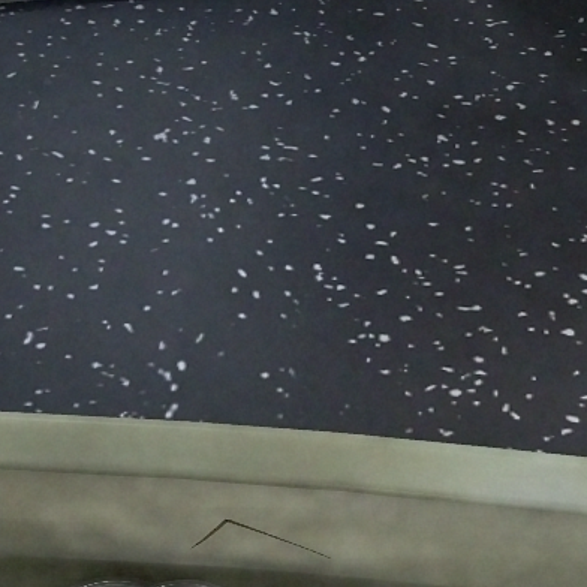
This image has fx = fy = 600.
When point column 193, row 99 and point column 470, row 348 are compared by distance to the camera, the closer is point column 470, row 348.
Point column 438, row 27 lies at roughly thirty-seven centimetres from the camera.
From the lens, point column 187, row 180 is about thirty-three centimetres away.
Point column 187, row 180 lies at a distance from point column 196, row 457 of about twenty-four centimetres.
The z-distance from the camera to point column 153, row 265 is thirty-one centimetres.
